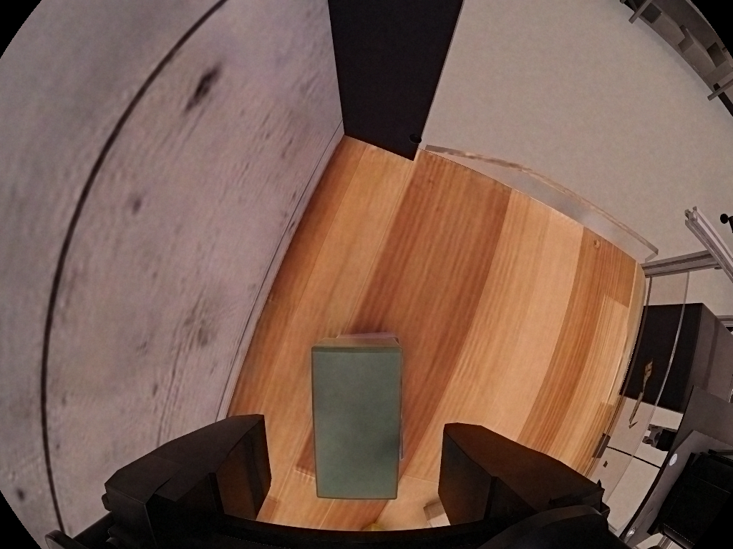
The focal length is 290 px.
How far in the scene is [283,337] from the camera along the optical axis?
0.489 ft

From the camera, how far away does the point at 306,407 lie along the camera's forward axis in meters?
0.14

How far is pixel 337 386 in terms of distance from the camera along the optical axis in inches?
3.55

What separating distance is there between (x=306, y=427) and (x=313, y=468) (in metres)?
0.03

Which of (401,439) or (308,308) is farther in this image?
(308,308)

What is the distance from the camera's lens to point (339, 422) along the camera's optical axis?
0.291 ft

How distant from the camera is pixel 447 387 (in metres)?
0.15

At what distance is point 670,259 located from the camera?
27.5 centimetres

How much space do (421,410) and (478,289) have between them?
73mm

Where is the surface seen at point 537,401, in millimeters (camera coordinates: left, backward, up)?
(-103, -144, -77)

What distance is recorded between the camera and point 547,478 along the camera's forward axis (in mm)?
36

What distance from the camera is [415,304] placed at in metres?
0.15

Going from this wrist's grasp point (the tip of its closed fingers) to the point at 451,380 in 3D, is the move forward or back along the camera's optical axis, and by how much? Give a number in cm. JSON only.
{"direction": "forward", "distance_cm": 7.1}

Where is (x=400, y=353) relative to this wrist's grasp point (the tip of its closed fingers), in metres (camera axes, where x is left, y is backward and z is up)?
(-0.015, -0.016, 0.028)

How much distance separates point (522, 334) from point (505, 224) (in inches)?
2.51

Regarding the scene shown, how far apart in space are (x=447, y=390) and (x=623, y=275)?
0.499ft

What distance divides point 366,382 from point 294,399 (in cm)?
7.5

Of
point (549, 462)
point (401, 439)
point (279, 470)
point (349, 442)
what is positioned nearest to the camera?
point (549, 462)

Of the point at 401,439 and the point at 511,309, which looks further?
the point at 511,309

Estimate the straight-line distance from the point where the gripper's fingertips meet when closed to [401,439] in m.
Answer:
0.05

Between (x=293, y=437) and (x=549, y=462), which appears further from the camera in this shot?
(x=293, y=437)

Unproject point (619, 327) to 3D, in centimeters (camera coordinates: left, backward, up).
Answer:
(-17.6, -14.9, -3.7)

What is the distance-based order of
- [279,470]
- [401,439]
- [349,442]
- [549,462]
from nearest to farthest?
[549,462], [349,442], [401,439], [279,470]

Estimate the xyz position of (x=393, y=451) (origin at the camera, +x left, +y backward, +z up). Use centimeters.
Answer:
(-0.9, -8.8, -6.1)

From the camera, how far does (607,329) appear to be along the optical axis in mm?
149

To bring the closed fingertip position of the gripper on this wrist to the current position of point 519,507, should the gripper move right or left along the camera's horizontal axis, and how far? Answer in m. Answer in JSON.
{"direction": "right", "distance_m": 0.028}

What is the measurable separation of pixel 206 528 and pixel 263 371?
117 millimetres
